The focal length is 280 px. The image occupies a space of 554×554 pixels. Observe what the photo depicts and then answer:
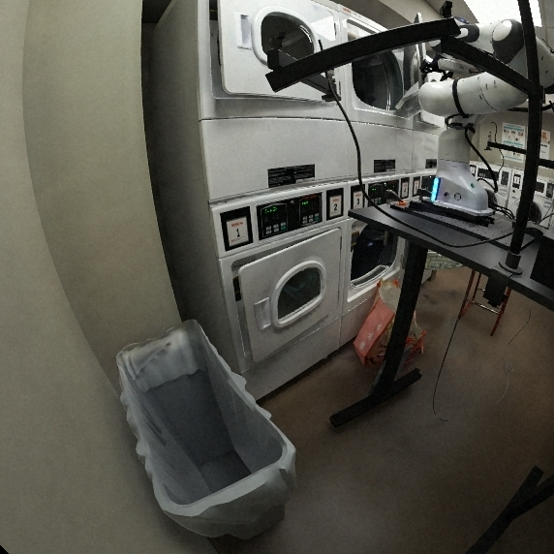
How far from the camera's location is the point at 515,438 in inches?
35.58

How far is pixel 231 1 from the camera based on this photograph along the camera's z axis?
0.534m

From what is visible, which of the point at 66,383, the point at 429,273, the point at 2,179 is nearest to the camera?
the point at 2,179

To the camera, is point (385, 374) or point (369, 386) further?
point (369, 386)

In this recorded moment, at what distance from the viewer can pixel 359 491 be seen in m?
0.921

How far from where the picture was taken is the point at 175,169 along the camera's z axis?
104.0cm

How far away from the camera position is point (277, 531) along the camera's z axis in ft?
2.601

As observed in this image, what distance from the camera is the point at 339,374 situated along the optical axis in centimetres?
158.0

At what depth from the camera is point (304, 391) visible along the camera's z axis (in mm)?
1488

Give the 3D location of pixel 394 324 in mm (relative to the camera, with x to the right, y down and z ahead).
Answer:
(492, 205, 1070)

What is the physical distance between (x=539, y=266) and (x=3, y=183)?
3.315 ft

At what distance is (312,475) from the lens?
1.029 metres

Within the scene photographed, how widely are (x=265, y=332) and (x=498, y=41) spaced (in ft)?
4.040

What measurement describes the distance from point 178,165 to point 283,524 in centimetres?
154.6

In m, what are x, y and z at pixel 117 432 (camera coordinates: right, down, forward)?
(-0.432, 0.425, 0.578)

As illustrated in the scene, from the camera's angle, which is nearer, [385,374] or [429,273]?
[385,374]

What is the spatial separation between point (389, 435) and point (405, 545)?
595 mm
